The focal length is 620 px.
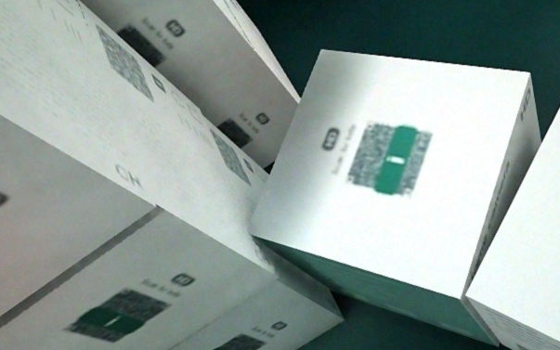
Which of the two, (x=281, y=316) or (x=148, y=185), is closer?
(x=148, y=185)

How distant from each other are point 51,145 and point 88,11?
10.9 cm

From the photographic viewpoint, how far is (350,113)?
0.809 ft

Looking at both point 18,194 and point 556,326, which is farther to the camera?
point 556,326

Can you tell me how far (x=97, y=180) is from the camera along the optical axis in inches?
6.14

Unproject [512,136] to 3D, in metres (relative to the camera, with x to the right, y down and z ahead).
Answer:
(0.082, -0.013, 0.217)

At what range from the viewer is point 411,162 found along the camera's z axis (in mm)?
227

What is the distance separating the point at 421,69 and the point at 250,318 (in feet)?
0.42

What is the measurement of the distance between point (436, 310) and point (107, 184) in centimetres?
14.8

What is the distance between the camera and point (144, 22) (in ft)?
0.86

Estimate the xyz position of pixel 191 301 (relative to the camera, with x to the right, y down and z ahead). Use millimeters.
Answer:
(-33, 47, 231)

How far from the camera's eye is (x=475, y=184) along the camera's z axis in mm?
213

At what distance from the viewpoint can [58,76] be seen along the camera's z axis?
0.17 m

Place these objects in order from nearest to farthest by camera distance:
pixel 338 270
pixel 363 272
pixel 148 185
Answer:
pixel 148 185 < pixel 363 272 < pixel 338 270

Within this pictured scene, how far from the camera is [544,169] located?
20.5 centimetres

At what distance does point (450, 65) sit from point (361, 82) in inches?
1.41

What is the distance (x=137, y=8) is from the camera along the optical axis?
0.26 meters

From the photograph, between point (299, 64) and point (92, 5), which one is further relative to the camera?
point (299, 64)

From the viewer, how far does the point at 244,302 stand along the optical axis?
9.98 inches

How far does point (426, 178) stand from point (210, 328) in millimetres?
110

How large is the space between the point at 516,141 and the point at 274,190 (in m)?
0.09

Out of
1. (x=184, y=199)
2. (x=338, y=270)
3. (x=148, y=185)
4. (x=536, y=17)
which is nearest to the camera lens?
(x=148, y=185)

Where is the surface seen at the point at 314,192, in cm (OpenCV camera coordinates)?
(1.3, 0.7, 23.9)
